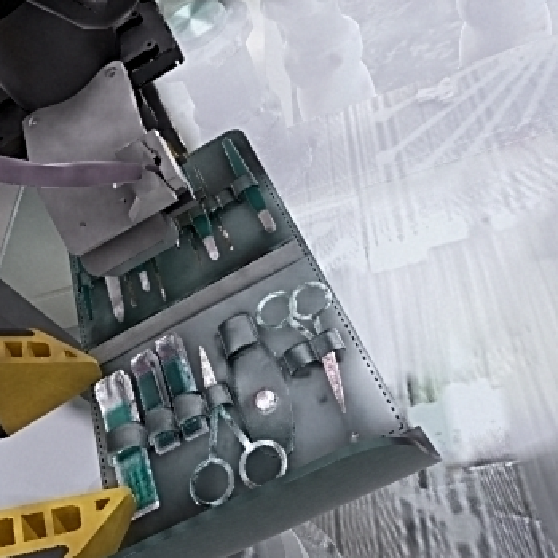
1. Give the range difference of the dark green manicure case located at (211, 303) relative to the scissors located at (230, 488).
6.8 cm
2. Give the range difference of the point at (11, 24) relative to the point at (249, 526).
6.0 cm
3. Give the range difference of the point at (192, 172) relative to the point at (362, 372).
11.9 cm
